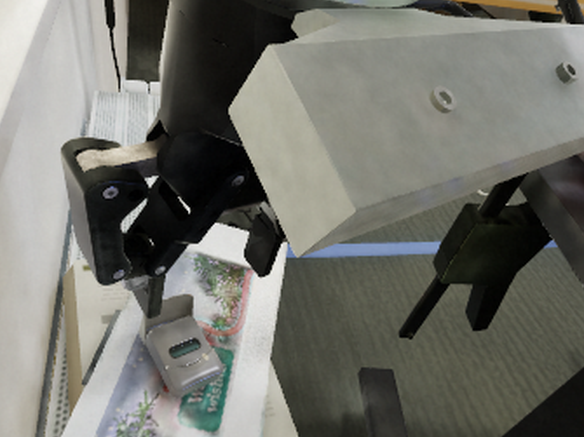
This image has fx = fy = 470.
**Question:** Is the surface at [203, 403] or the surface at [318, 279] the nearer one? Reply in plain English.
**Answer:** Of the surface at [318, 279] and the surface at [203, 403], the one nearer the lens is the surface at [203, 403].

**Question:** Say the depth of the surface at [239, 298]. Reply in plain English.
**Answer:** Seen from the camera, the surface at [239, 298] lies at a depth of 15.8 inches.

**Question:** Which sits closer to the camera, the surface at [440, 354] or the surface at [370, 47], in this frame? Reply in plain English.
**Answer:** In the comparison between the surface at [440, 354] and the surface at [370, 47], the closer to the camera is the surface at [370, 47].

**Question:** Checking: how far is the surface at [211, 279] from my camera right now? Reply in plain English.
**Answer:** The surface at [211, 279] sits 16.0 inches from the camera.

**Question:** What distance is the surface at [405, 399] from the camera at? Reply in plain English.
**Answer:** The distance between the camera and the surface at [405, 399] comes out to 39.2 inches.

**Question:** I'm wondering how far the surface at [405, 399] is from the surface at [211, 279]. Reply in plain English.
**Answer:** The actual distance between the surface at [211, 279] and the surface at [405, 399] is close to 29.6 inches.

